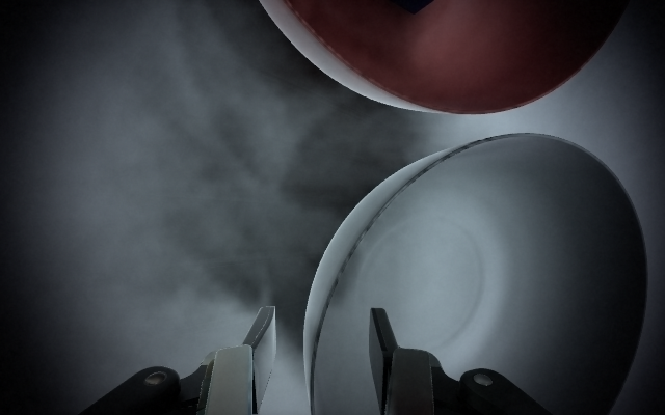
Query: left or right for the spot at <210, 92>
Result: left
Query: Which sits nearest the claw tips: the spot at <535, 36> or the spot at <430, 145>?
Result: the spot at <430, 145>
Query: Report the depth value at the spot at <210, 92>.
Result: 14.7 cm
